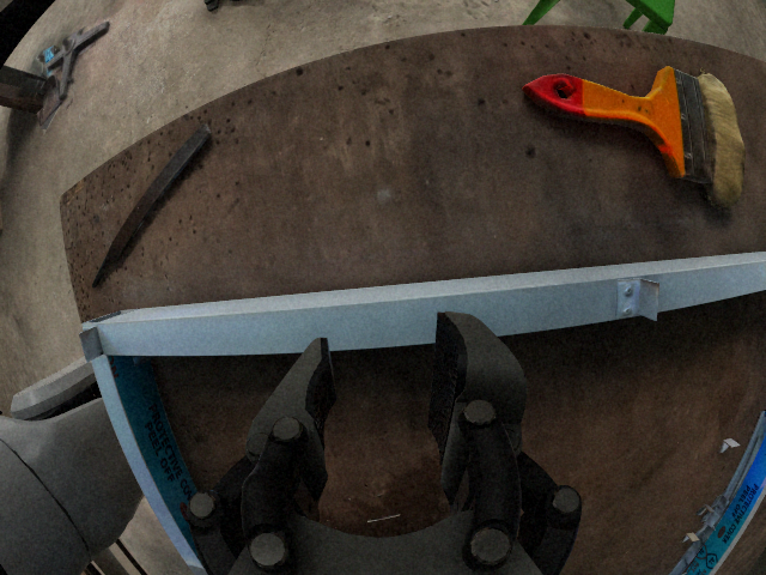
What left-right shift would put the TCP in line with the grey flat file seen at <138, 215> (centimeters)? No need to be exact.
=> 20 cm left
I need to line up with the orange paint brush seen at <693, 108>. How far sideways (centimeters)? No need to be exact.
=> 26 cm right
Between the surface at <399, 324> and the surface at <180, 155>, which lies closer to the gripper fingers?
=> the surface at <399, 324>
Would you need to slide right to line up with the surface at <718, 131>? Return a boolean.
=> true
